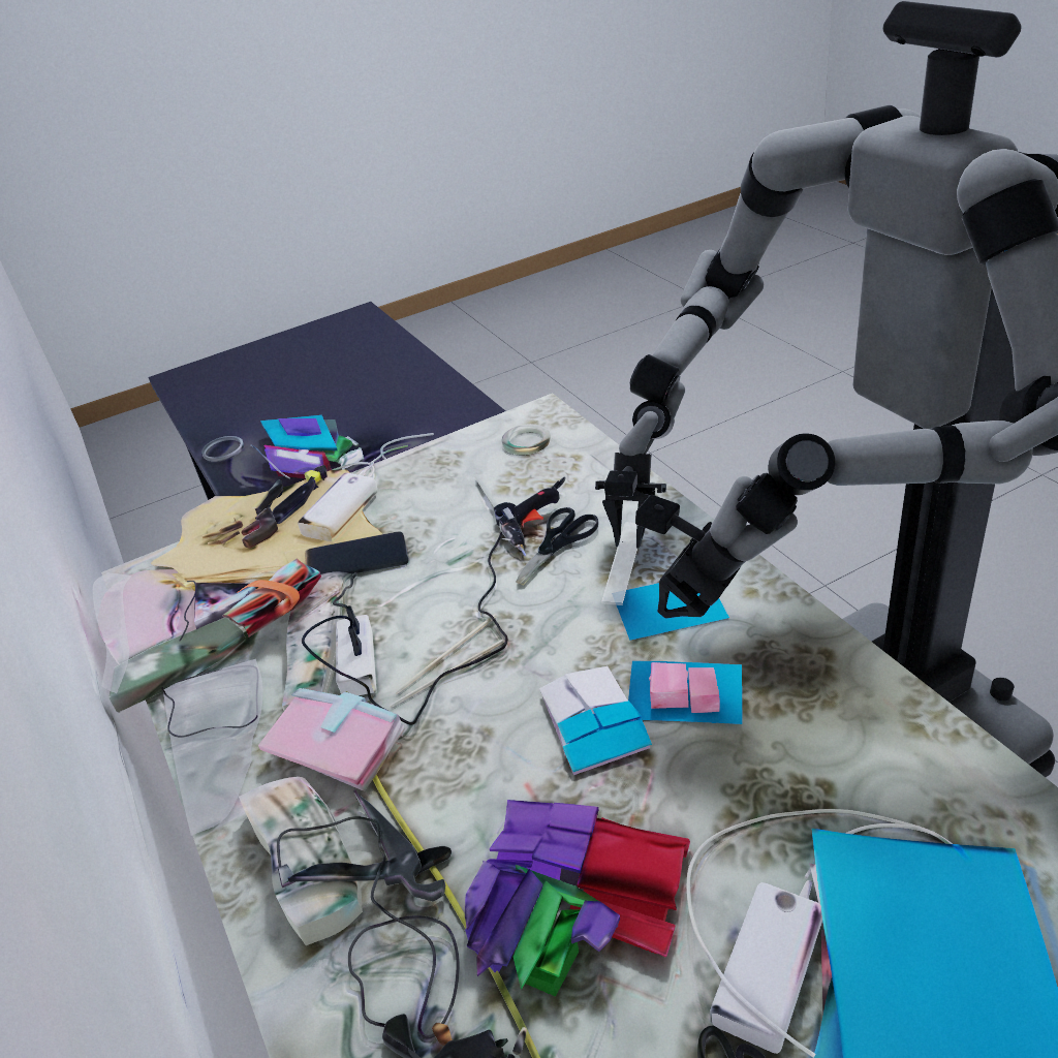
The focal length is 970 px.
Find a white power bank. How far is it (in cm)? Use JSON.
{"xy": [766, 955], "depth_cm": 96.4}
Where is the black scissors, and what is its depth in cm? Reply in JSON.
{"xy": [557, 542], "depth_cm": 156.1}
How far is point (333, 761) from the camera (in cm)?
122.6
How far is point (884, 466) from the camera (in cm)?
107.2
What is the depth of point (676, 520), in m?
1.172
